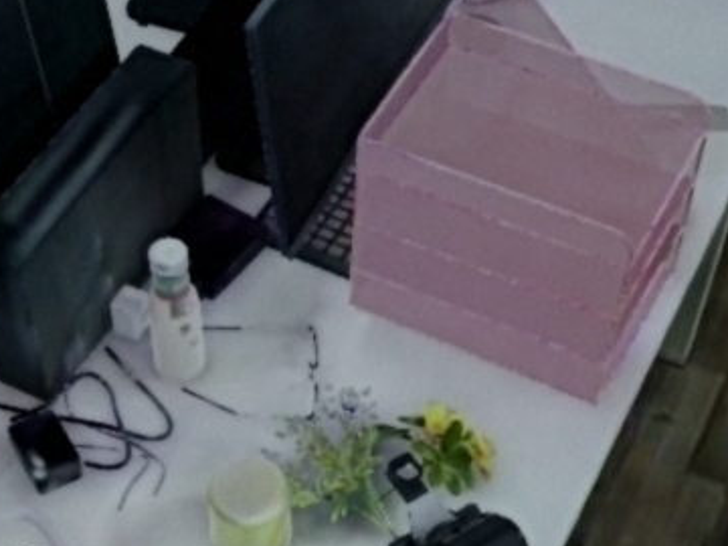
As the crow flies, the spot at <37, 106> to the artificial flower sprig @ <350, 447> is 54cm.
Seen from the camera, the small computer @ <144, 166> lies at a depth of 177cm.
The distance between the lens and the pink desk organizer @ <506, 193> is 161cm.
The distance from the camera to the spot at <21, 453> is 168cm.
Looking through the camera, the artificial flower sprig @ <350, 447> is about 167cm away.
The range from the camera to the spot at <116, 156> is 169cm.
